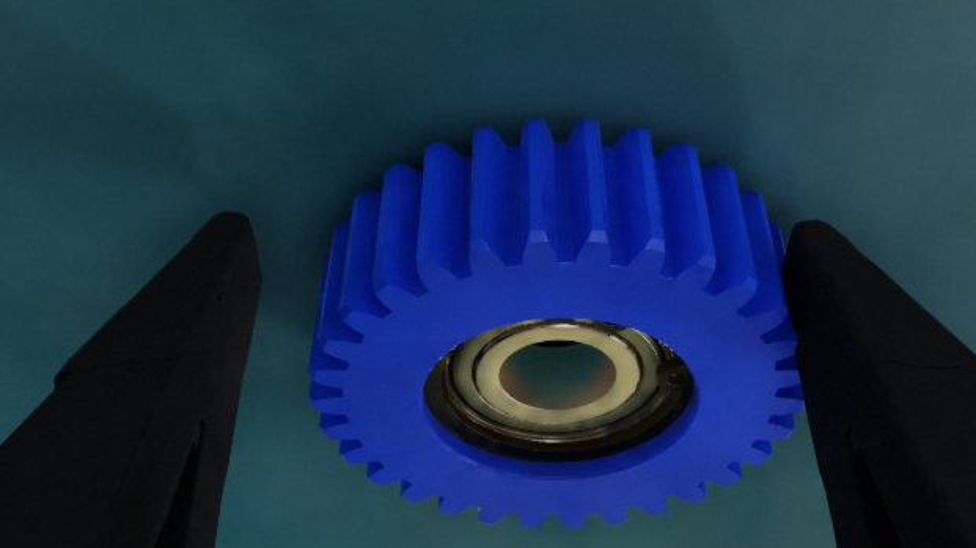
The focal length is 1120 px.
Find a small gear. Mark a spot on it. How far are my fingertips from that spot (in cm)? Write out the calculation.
Where the fingertips would meet: pixel (522, 275), depth ≈ 13.3 cm
Small gear: pixel (432, 420), depth ≈ 14.9 cm
Ahead = object depth − fingertip depth = 14.9 − 13.3 = 1.6 cm
Right of the fingertips ≈ -1.2 cm
Down from the fingertips ≈ 2.0 cm
Total distance = √(ahead² + right² + down²) = √(1.6² + (-1.2)² + 2.0²) = 2.8 cm
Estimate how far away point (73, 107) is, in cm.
13.5
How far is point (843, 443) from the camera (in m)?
0.12
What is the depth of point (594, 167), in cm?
12.9
